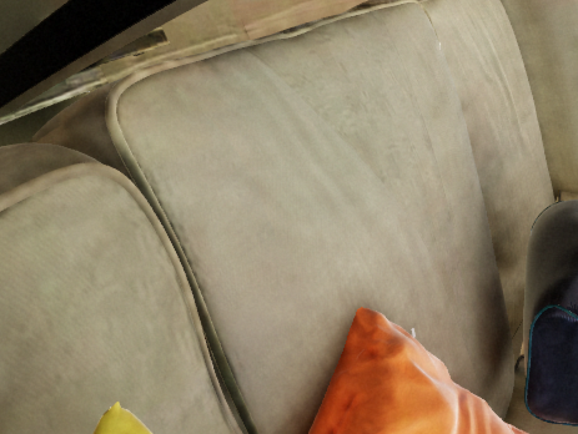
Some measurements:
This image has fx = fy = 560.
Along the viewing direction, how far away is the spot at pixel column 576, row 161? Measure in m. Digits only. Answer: 1.222
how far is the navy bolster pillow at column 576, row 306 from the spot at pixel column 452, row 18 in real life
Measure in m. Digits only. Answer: 0.600
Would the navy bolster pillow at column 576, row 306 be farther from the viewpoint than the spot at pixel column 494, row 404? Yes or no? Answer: No
